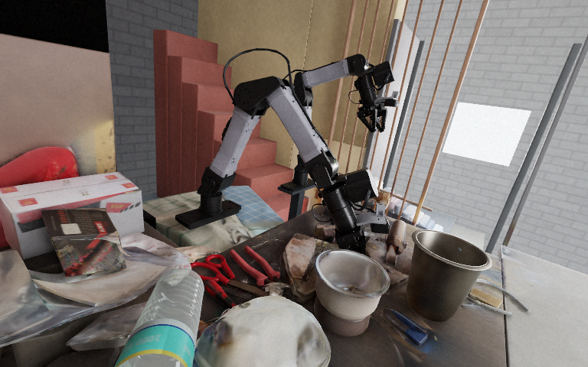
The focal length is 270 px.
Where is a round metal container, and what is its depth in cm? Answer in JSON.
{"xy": [350, 300], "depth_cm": 44.2}
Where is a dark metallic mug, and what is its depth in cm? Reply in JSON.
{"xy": [437, 270], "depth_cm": 49.6}
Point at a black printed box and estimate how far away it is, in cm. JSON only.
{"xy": [89, 238], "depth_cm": 43.5}
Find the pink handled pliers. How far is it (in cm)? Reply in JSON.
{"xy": [259, 277], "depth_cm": 56.3}
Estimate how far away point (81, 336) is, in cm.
34.3
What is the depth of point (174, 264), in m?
0.533
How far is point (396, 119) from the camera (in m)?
2.157
